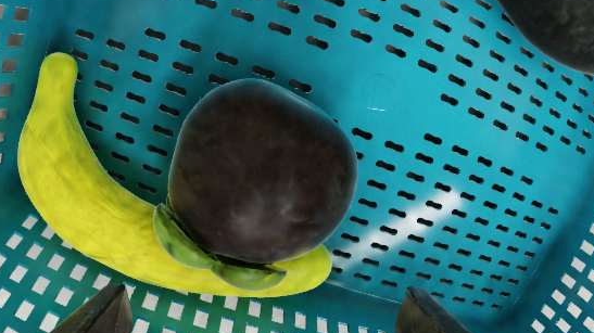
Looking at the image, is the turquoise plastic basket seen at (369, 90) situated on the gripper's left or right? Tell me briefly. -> Confirmed: right.
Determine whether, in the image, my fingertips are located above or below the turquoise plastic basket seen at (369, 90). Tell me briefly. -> The fingertips appear below the turquoise plastic basket seen at (369, 90) in the image.
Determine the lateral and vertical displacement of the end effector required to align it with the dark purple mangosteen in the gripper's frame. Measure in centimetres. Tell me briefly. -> 0.3 cm right and 3.9 cm up, then it's aligned.
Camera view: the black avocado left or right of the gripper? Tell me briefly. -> Should be right.
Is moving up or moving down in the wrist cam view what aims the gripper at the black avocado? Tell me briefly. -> Shift up.
